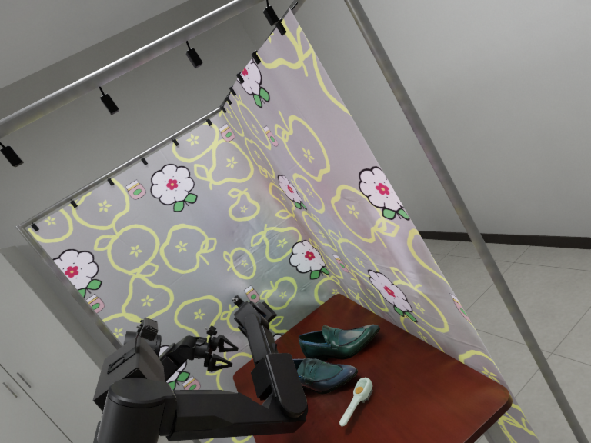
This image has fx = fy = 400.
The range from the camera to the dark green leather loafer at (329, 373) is 1.29 m.
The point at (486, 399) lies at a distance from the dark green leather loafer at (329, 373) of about 0.49 m.
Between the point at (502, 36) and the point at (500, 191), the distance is 0.99 m.
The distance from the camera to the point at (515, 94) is 2.12 m.
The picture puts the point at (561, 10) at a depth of 1.73 m.
